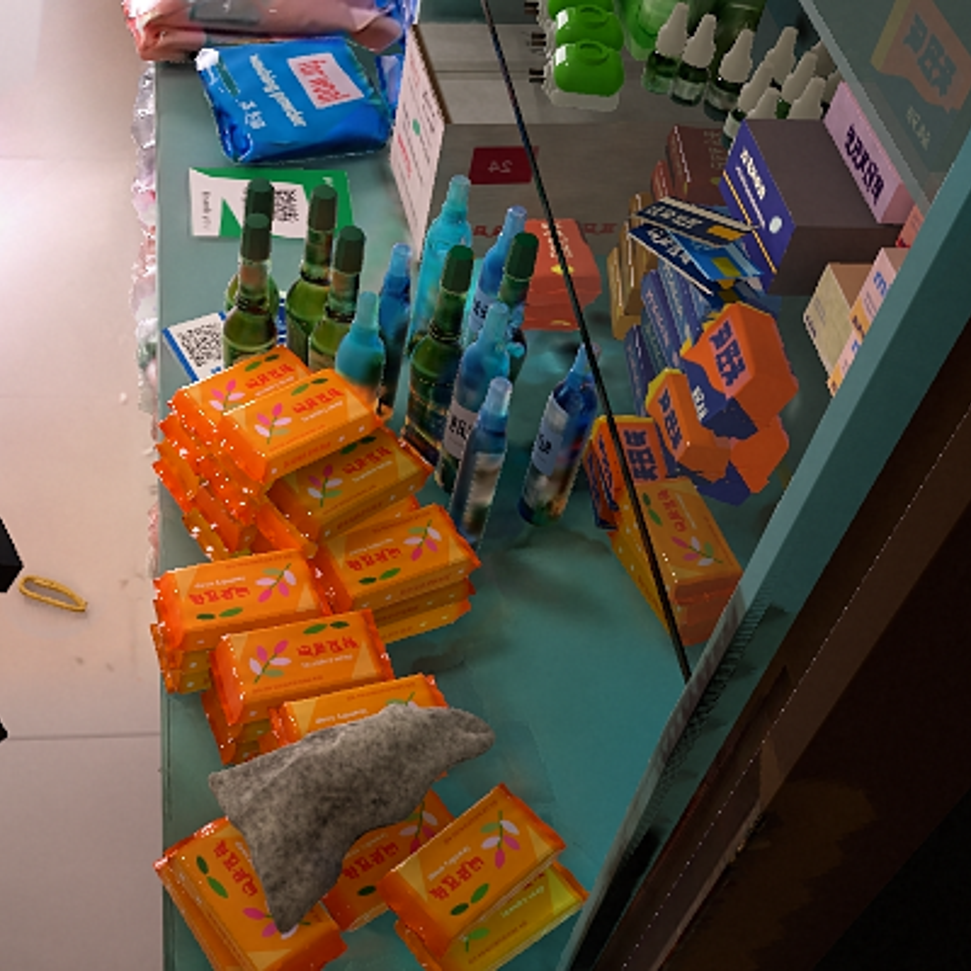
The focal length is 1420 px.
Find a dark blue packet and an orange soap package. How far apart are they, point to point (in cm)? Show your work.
Dark blue packet: pixel (690, 248), depth ≈ 109.9 cm
Orange soap package: pixel (248, 673), depth ≈ 104.3 cm
Gap in the image plane ≈ 46.6 cm
Depth gap = 109.9 - 104.3 = 5.6 cm
Total distance = √(gap in the image plane² + depth gap²) = √(46.6² + 5.6²) = 46.9 cm
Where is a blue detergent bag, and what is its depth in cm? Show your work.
Position in the image: (275, 100)
Opposite edges: (211, 107), (380, 93)
Size in the image = √((380 - 211)² + (107 - 93)²) = 170 px
Real size ≈ 20.1 cm
Depth = focal length × real size / size in the image = 1420 × 20.1 / 170 = 167.9 cm
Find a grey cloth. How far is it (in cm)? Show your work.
Position in the image: (379, 787)
Opposite edges: (250, 853), (494, 737)
Size in the image = √((494 - 250)² + (853 - 737)²) = 270 px
Real size ≈ 19.2 cm
Depth = focal length × real size / size in the image = 1420 × 19.2 / 270 = 101.0 cm
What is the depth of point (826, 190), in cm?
107.5
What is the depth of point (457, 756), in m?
1.003
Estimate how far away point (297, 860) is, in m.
0.953
